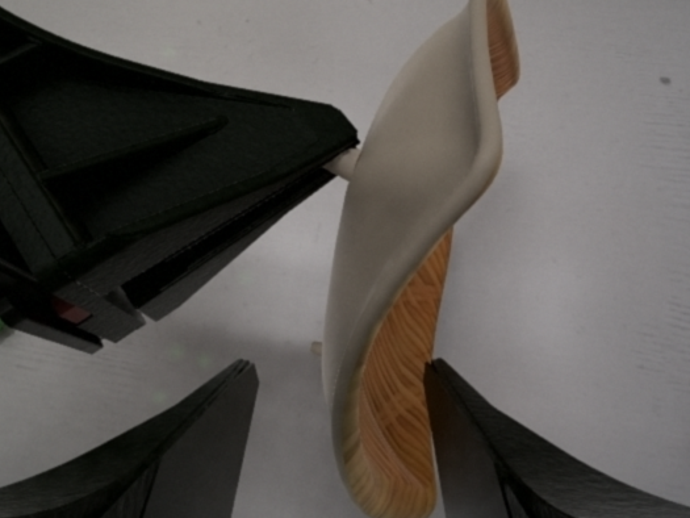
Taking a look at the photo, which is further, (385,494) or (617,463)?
(617,463)

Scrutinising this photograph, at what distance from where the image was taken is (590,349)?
0.304 meters

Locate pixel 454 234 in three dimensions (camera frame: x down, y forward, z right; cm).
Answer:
(-1.5, 33.2, 6.6)

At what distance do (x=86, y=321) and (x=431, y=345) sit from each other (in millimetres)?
178

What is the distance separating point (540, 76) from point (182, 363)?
0.292 m

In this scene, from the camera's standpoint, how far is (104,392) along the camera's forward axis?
33.0 centimetres

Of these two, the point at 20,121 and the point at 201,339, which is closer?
the point at 20,121

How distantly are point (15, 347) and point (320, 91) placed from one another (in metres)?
0.258

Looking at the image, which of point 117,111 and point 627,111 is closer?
point 117,111

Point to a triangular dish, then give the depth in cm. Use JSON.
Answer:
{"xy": [377, 438], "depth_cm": 22.4}

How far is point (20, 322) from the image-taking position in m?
0.117

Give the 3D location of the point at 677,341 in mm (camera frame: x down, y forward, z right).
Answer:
(45, 300, 182)

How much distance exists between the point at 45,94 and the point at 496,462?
0.463ft

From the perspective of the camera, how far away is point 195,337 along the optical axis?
333 millimetres

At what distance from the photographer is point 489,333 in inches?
12.31

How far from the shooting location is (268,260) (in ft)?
1.120

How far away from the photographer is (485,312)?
31.6 centimetres

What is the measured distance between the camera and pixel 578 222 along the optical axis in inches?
12.79
